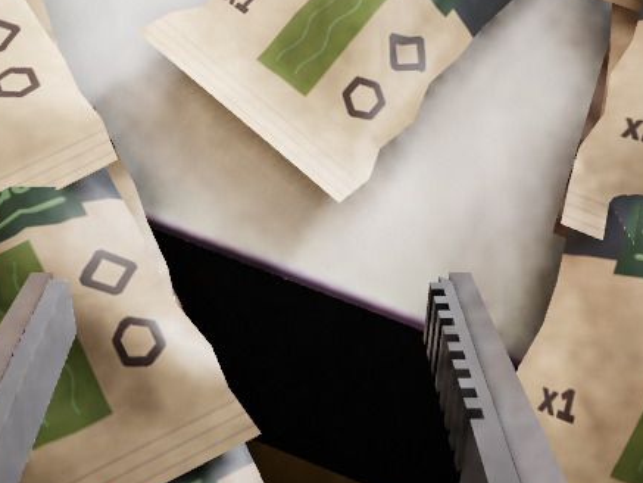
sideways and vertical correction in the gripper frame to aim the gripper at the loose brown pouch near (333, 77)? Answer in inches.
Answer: right 0.7, up 0.7
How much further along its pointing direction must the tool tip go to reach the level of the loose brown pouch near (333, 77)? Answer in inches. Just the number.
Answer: 2.8
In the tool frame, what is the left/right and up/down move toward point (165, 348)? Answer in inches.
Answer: left 0.7, down 0.8
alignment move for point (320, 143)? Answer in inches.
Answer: right 0.6, up 0.1
